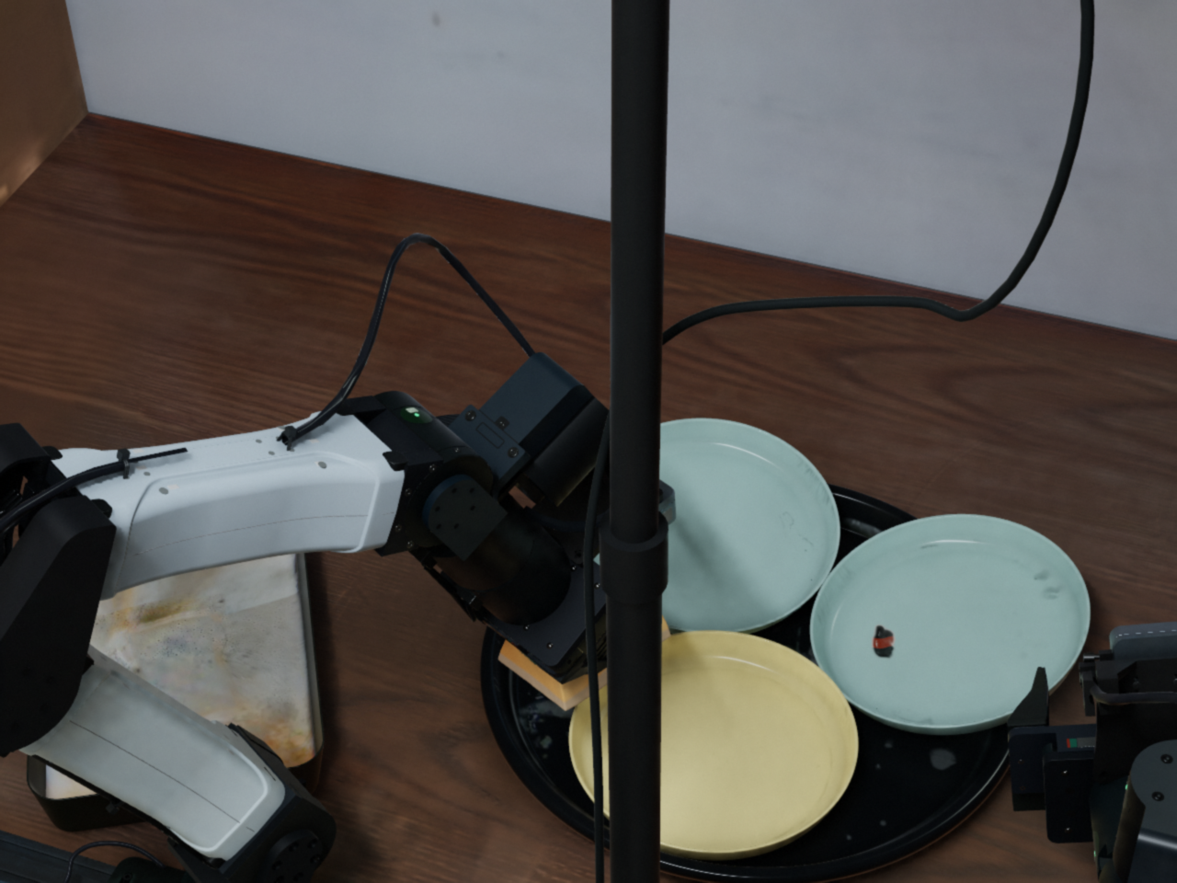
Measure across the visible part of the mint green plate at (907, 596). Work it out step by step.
Physical span: about 18.5 cm
Opposite edges: (810, 624), (1089, 624)
Span in the image = 1089 - 810 = 279 px
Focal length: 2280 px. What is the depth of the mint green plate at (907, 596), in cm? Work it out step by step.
Depth = focal length * physical span / span in the image = 2280 * 18.5 / 279 = 151.2 cm
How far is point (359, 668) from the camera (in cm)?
154.4
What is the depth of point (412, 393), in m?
1.754
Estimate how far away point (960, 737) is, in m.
1.484
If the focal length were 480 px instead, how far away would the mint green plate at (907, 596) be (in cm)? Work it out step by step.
Depth = focal length * physical span / span in the image = 480 * 18.5 / 279 = 31.8 cm
